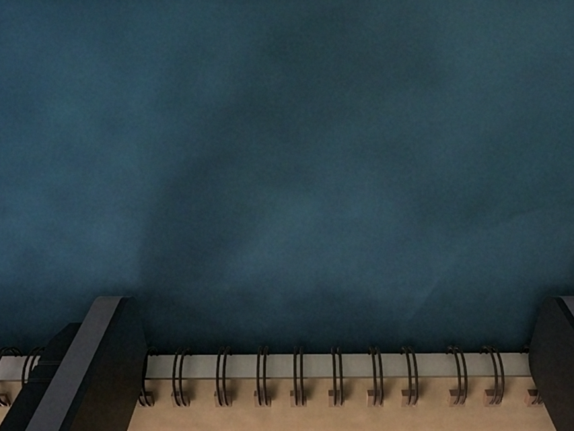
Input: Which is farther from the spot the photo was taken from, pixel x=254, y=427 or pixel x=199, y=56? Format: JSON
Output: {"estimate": "pixel x=254, y=427"}
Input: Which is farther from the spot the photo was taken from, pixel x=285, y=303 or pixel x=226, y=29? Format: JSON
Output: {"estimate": "pixel x=285, y=303"}
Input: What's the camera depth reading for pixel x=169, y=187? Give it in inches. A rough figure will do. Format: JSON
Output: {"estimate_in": 4}
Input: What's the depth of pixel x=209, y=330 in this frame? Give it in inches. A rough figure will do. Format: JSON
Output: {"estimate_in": 5}
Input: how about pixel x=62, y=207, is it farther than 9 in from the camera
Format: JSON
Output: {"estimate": false}
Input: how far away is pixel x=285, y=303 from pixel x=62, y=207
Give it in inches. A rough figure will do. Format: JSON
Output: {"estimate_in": 2}
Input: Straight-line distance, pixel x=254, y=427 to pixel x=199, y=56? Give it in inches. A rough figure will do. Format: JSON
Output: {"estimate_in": 3}
